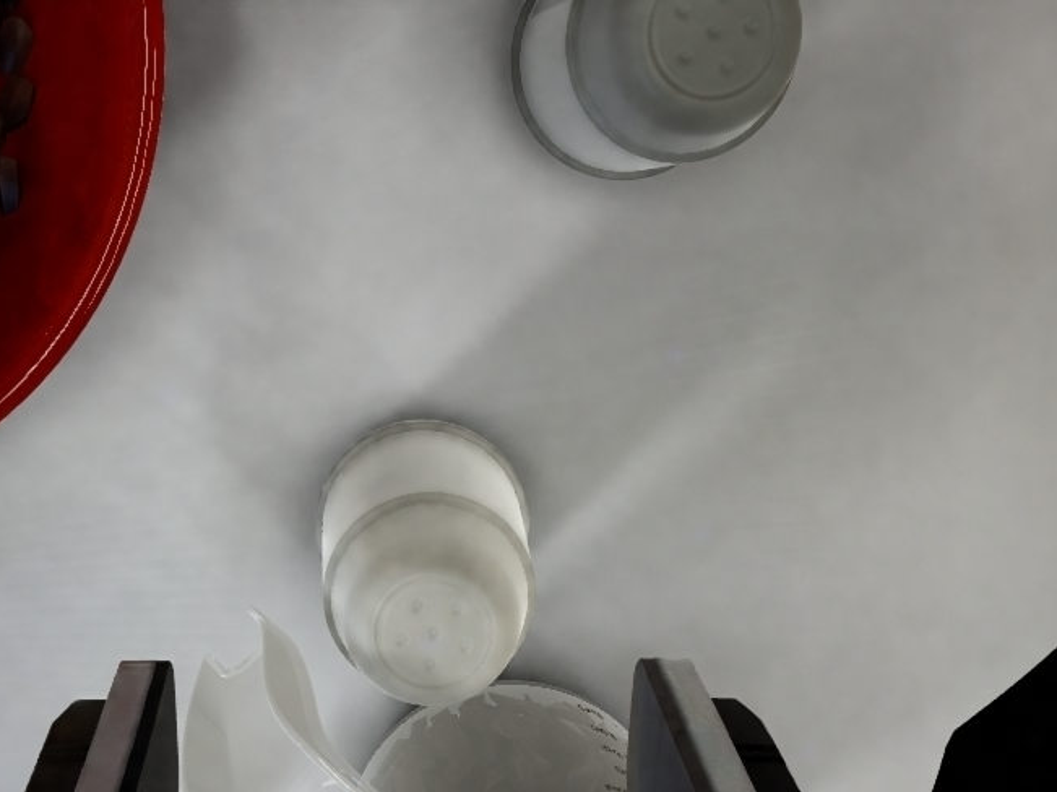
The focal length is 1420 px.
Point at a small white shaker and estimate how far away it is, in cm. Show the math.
Location: (403, 555)
Edges: (323, 573), (528, 552)
Size in the image = √((528 − 323)² + (573 − 552)²) = 206 px
True size ≈ 3.6 cm
Distance from the camera = focal length × true size ÷ size in the image = 1420 × 3.6 ÷ 206 = 24.8 cm
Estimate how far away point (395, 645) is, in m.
0.235
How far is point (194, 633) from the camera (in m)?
0.311
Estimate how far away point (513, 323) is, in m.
0.294
